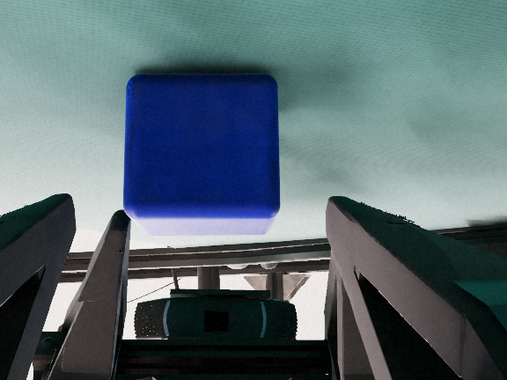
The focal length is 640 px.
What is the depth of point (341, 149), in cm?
25.6
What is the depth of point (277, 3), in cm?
13.6
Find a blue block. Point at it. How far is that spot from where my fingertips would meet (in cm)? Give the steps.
Where the fingertips would meet: pixel (201, 201), depth ≈ 16.3 cm
Blue block: pixel (232, 161), depth ≈ 16.5 cm
Ahead = object depth - fingertip depth = 16.5 - 16.3 = 0.2 cm
Right of the fingertips ≈ 0.8 cm
Down from the fingertips ≈ -1.0 cm
Straight-line distance = sqrt(ahead^2 + right^2 + down^2) = sqrt(0.2^2 + 0.8^2 + (-1.0)^2) = 1.3 cm
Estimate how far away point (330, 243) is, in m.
0.163
